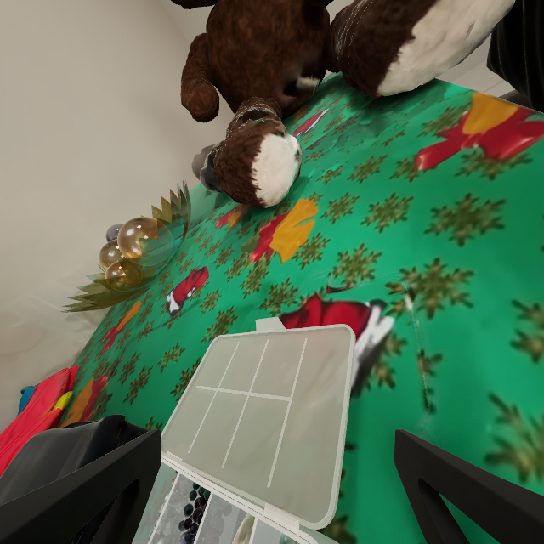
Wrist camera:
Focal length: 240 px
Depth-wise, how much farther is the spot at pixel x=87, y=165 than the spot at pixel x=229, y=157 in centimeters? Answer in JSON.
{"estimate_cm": 45.8}

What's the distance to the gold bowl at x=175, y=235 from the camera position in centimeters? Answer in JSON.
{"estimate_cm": 47.6}

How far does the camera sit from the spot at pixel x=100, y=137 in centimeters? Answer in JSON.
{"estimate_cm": 84.8}

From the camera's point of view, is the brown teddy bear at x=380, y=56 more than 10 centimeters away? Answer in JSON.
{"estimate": true}

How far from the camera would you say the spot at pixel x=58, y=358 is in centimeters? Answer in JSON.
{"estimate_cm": 53.8}

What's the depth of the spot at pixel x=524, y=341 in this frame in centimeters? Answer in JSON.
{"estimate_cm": 10.7}

